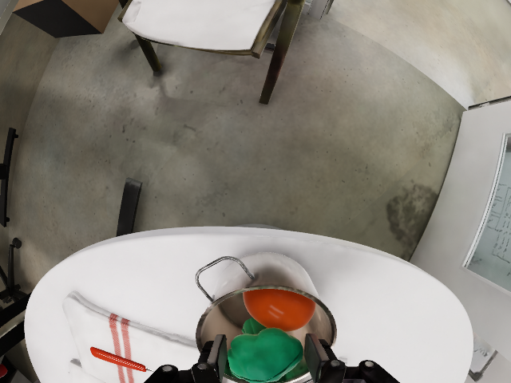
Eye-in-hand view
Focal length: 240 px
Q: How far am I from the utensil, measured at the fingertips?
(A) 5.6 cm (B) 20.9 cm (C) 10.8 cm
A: (B) 20.9 cm
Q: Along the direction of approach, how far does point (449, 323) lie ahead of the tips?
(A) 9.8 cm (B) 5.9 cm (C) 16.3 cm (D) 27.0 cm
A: (B) 5.9 cm
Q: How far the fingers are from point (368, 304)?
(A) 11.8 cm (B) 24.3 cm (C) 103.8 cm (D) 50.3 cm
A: (A) 11.8 cm
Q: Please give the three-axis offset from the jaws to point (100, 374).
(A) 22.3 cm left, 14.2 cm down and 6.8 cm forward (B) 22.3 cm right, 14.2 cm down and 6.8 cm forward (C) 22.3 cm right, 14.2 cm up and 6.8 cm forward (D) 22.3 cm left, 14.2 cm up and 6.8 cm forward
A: (A) 22.3 cm left, 14.2 cm down and 6.8 cm forward
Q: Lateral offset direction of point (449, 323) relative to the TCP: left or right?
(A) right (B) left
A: (A) right
